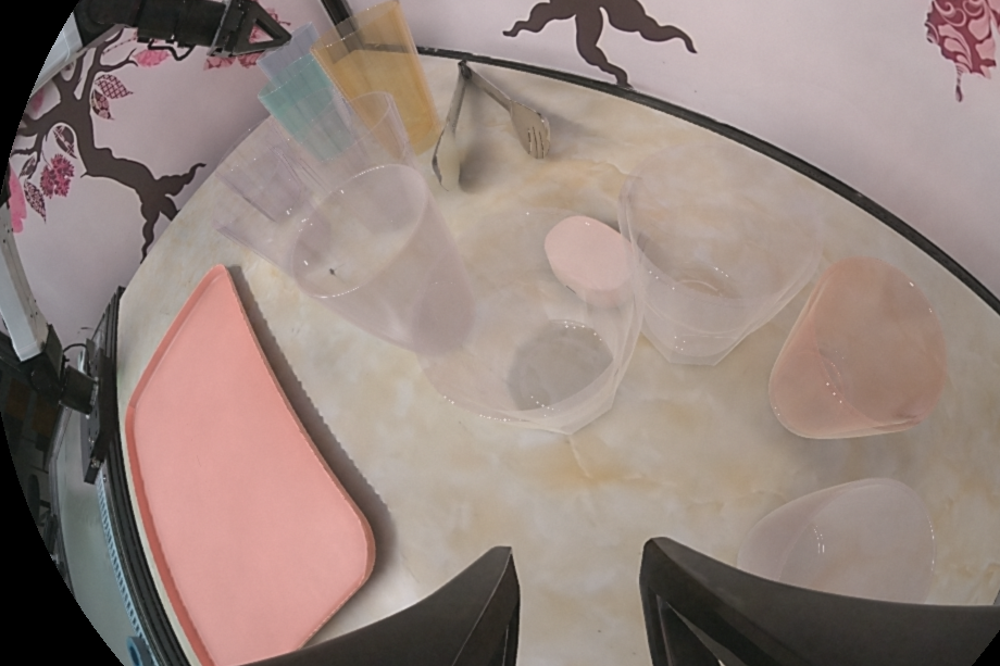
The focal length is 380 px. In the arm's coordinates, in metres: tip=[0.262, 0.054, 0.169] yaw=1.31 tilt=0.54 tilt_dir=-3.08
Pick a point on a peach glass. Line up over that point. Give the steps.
Peach glass: at (837, 377)
Where the gripper would land: (603, 525)
Error right in the picture: about 0.133 m
Error up in the picture: about 0.060 m
Picture right, in the arm's axes = (cos(yaw), sin(yaw)) = (cos(1.31), sin(1.31)) = (0.258, 0.966)
Picture up, in the arm's axes = (-sin(yaw), cos(yaw)) = (-0.966, 0.258)
Move = error right * picture right + error up * picture up = 0.133 * (0.258, 0.966) + 0.060 * (-0.966, 0.258) = (-0.024, 0.144) m
New position = tip + move = (0.262, 0.054) + (-0.024, 0.144) = (0.238, 0.198) m
Length of the move = sqrt((-0.024)^2 + 0.144^2) = 0.146 m
Lined up already (within 0.02 m)? 0.146 >= 0.02, so no
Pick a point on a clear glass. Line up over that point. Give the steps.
Clear glass: at (487, 321)
Where the gripper would land: (603, 525)
Error right in the picture: about -0.050 m
Error up in the picture: about 0.096 m
Picture right, in the arm's axes = (cos(yaw), sin(yaw)) = (cos(1.31), sin(1.31)) = (0.258, 0.966)
Picture up, in the arm's axes = (-sin(yaw), cos(yaw)) = (-0.966, 0.258)
Move = error right * picture right + error up * picture up = -0.050 * (0.258, 0.966) + 0.096 * (-0.966, 0.258) = (-0.106, -0.024) m
New position = tip + move = (0.262, 0.054) + (-0.106, -0.024) = (0.156, 0.030) m
Length of the move = sqrt((-0.106)^2 + (-0.024)^2) = 0.109 m
Lined up already (within 0.02 m)? 0.109 >= 0.02, so no
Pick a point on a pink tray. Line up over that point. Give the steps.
Pink tray: at (238, 527)
Where the gripper would land: (603, 525)
Error right in the picture: about -0.265 m
Error up in the picture: about -0.044 m
Picture right, in the arm's axes = (cos(yaw), sin(yaw)) = (cos(1.31), sin(1.31)) = (0.258, 0.966)
Picture up, in the arm's axes = (-sin(yaw), cos(yaw)) = (-0.966, 0.258)
Move = error right * picture right + error up * picture up = -0.265 * (0.258, 0.966) + (-0.044) * (-0.966, 0.258) = (-0.026, -0.267) m
New position = tip + move = (0.262, 0.054) + (-0.026, -0.267) = (0.236, -0.213) m
Length of the move = sqrt((-0.026)^2 + (-0.267)^2) = 0.268 m
Lined up already (within 0.02 m)? 0.268 >= 0.02, so no
